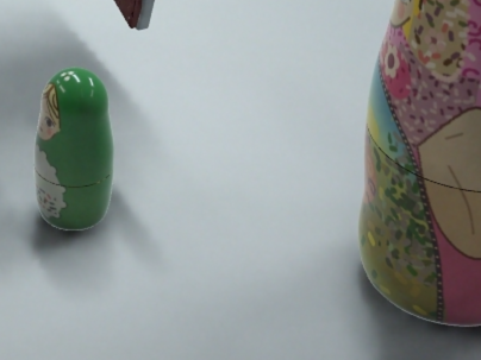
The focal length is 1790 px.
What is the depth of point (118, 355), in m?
0.64
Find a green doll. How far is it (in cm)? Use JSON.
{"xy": [69, 112], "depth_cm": 67.1}
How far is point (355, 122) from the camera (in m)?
0.77
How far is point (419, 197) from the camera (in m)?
0.63
